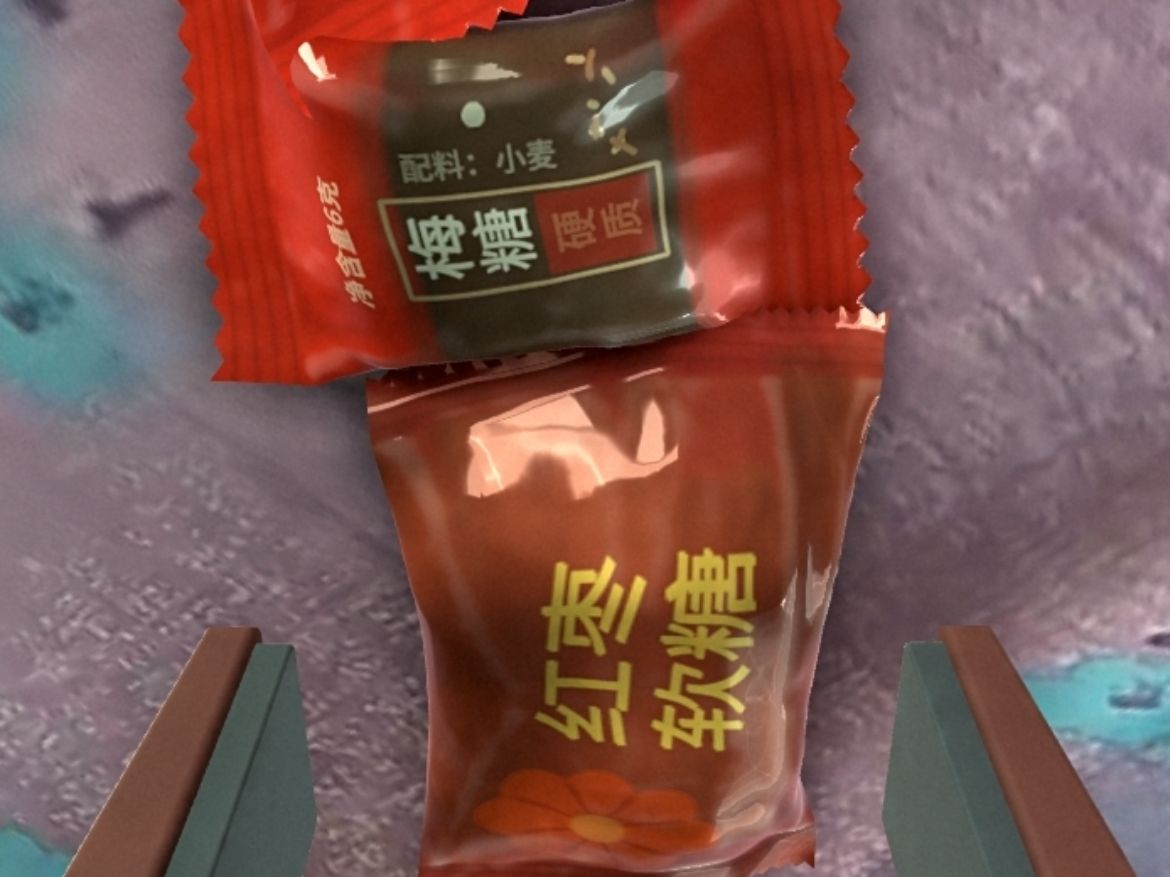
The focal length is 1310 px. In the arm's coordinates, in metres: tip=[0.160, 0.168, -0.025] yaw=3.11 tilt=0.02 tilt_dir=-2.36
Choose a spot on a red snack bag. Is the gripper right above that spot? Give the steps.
Red snack bag: pixel (621, 661)
Spot straight below the gripper: (598, 643)
Error right in the image: about 0.002 m
Error up in the image: about -0.002 m
Image right, in the arm's axes = (cos(yaw), sin(yaw)) = (cos(3.11), sin(3.11)) = (-1.000, 0.032)
Image up, in the arm's axes = (-sin(yaw), cos(yaw)) = (-0.032, -1.000)
Move = error right * image right + error up * image up = 0.002 * (-1.000, 0.032) + (-0.002) * (-0.032, -1.000) = (-0.002, 0.002) m
Target = tip + move = (0.160, 0.168) + (-0.002, 0.002) = (0.158, 0.170) m
Length of the move = sqrt((-0.002)^2 + 0.002^2) = 0.003 m
Lined up (within 0.02 m)? 0.003 < 0.02, so yes
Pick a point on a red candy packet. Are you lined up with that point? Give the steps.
Red candy packet: pixel (622, 134)
Spot straight below the gripper: (598, 643)
Error right in the image: about 0.002 m
Error up in the image: about 0.044 m
Image right, in the arm's axes = (cos(yaw), sin(yaw)) = (cos(3.11), sin(3.11)) = (-1.000, 0.032)
Image up, in the arm's axes = (-sin(yaw), cos(yaw)) = (-0.032, -1.000)
Move = error right * image right + error up * image up = 0.002 * (-1.000, 0.032) + 0.044 * (-0.032, -1.000) = (-0.003, -0.044) m
Target = tip + move = (0.160, 0.168) + (-0.003, -0.044) = (0.157, 0.124) m
Length of the move = sqrt((-0.003)^2 + (-0.044)^2) = 0.044 m
Lined up (within 0.02 m)? 0.044 >= 0.02, so no
